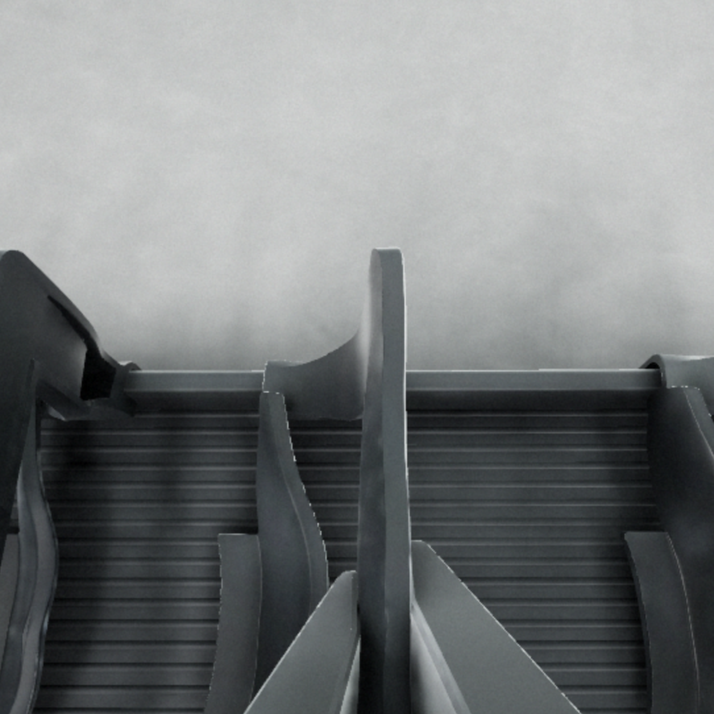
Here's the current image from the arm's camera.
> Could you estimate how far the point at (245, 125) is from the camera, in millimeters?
222 millimeters
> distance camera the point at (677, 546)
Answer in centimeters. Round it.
12 centimeters
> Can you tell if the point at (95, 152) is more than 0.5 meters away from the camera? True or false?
False
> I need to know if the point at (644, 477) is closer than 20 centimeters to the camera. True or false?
True
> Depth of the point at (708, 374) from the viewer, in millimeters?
120 millimeters
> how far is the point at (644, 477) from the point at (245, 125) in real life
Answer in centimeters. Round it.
19 centimeters
